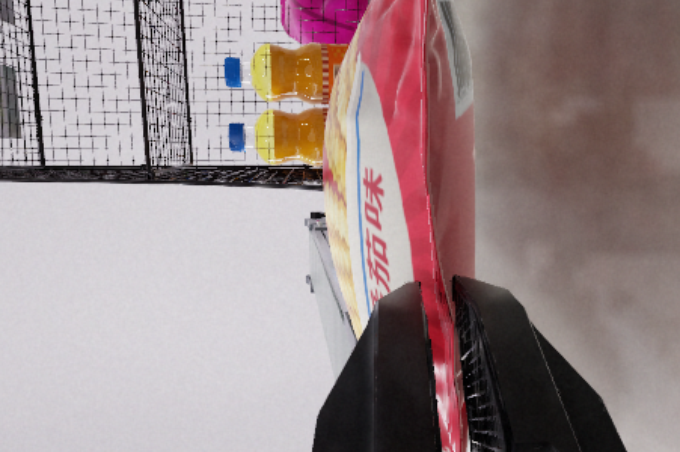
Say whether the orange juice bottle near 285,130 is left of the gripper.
yes
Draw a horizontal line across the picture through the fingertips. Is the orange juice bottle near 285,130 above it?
Yes.
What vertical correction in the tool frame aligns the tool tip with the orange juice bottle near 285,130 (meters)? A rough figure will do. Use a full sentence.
In the tool frame, the vertical correction needed to align with the orange juice bottle near 285,130 is 0.08 m down.
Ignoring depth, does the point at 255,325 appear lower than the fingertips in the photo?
Yes.
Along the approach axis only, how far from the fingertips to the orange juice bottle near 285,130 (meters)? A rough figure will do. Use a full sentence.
Along where the gripper points, the separation between its tips and the orange juice bottle near 285,130 is 0.41 m.
